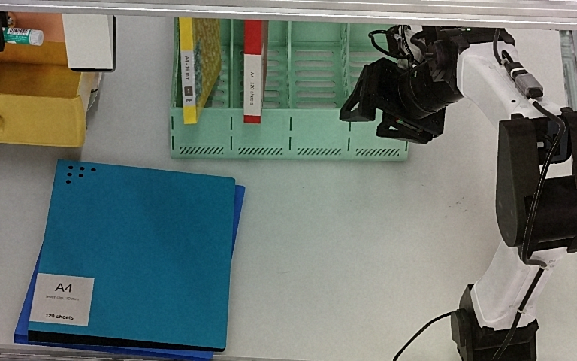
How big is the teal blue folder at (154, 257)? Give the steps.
Real span: about 23.7 cm
Edge pixels: (41, 250), (230, 263)
Apparent span = sqrt((230 - 41)^2 + (263 - 250)^2) = 189 px
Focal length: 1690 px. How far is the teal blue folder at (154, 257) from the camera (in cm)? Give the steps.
Depth = focal length * real span / apparent span = 1690 * 23.7 / 189 = 211.9 cm
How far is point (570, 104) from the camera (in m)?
2.419
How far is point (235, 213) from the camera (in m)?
2.214
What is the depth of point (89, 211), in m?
2.170
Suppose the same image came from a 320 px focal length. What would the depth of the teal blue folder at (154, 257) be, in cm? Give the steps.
Depth = focal length * real span / apparent span = 320 * 23.7 / 189 = 40.1 cm
